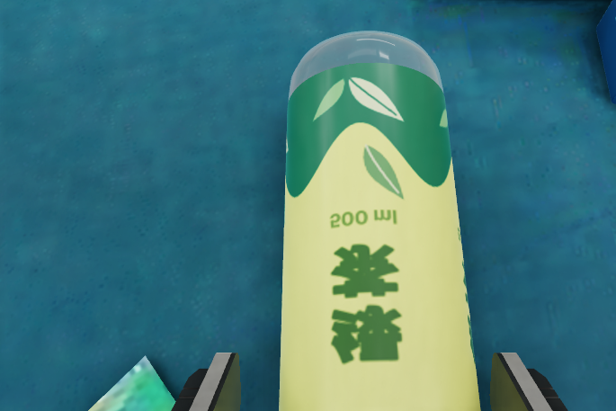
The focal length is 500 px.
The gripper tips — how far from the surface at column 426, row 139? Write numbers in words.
eight centimetres
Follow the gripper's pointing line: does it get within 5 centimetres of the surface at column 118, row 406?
nope
